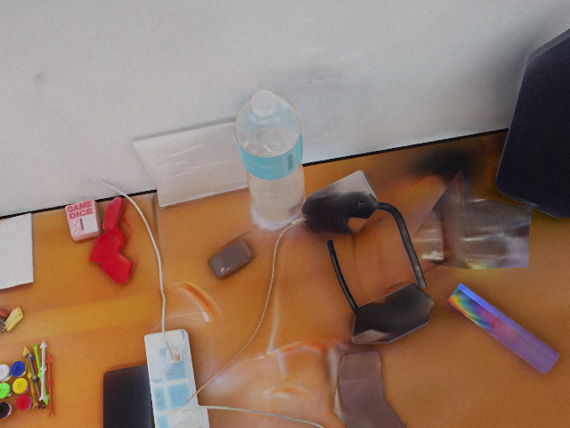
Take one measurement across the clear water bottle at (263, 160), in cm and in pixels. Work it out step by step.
Real size ≈ 8.7 cm
Endpoints: (243, 163), (302, 155)
Apparent size = sqrt((302 - 243)^2 + (163 - 155)^2) = 60 px
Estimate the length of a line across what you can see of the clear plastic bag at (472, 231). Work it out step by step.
Real size ≈ 18.0 cm
Endpoints: (432, 208), (528, 264)
Apparent size = sqrt((528 - 432)^2 + (264 - 208)^2) = 111 px
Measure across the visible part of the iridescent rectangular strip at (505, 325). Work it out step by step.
Real size ≈ 3.8 cm
Endpoints: (496, 338), (511, 318)
Apparent size = sqrt((511 - 496)^2 + (338 - 318)^2) = 25 px
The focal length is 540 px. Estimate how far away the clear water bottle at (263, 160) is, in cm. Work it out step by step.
Depth = focal length * real size / apparent size = 540 * 8.7 / 60 = 78.3 cm
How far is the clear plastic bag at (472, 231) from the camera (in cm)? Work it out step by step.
Depth = focal length * real size / apparent size = 540 * 18.0 / 111 = 87.6 cm
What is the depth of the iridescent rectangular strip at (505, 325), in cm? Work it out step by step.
Depth = focal length * real size / apparent size = 540 * 3.8 / 25 = 82.1 cm
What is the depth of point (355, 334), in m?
0.840
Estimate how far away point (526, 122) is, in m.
0.833
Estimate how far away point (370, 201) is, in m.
0.851
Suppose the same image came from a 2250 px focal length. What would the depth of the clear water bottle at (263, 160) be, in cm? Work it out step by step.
Depth = focal length * real size / apparent size = 2250 * 8.7 / 60 = 326.2 cm
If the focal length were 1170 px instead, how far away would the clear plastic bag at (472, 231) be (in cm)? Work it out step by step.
Depth = focal length * real size / apparent size = 1170 * 18.0 / 111 = 189.7 cm
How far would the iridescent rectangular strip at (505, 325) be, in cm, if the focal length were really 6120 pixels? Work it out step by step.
Depth = focal length * real size / apparent size = 6120 * 3.8 / 25 = 930.2 cm
